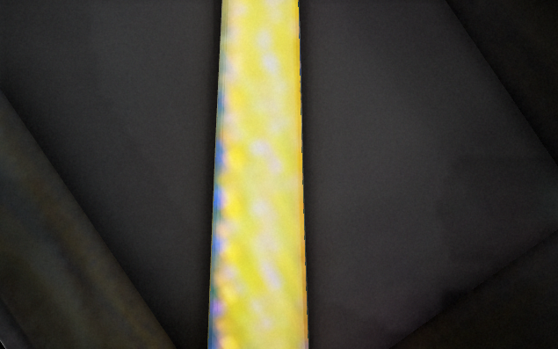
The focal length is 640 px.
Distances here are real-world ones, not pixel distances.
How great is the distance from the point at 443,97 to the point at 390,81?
0.017 m

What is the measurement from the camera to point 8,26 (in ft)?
0.651

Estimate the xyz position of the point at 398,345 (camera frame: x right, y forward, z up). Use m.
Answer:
(0.037, 0.199, -0.053)

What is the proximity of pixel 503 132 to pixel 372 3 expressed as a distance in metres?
0.058

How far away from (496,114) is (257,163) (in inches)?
3.06

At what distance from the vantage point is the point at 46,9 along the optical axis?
0.652 feet

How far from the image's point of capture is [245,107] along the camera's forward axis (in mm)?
189

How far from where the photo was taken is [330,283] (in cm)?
20.0

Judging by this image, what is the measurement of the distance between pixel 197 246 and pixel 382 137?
0.221 feet

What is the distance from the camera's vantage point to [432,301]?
0.661ft

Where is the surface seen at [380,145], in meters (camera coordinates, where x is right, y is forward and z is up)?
(0.032, 0.201, 0.009)

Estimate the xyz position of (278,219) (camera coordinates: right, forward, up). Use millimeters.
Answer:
(0, 189, -13)

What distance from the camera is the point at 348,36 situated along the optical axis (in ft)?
0.661

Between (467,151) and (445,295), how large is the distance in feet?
0.151

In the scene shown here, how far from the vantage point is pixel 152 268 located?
19.8 cm

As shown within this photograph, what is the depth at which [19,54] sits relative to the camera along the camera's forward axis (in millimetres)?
198

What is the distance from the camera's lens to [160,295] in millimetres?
198
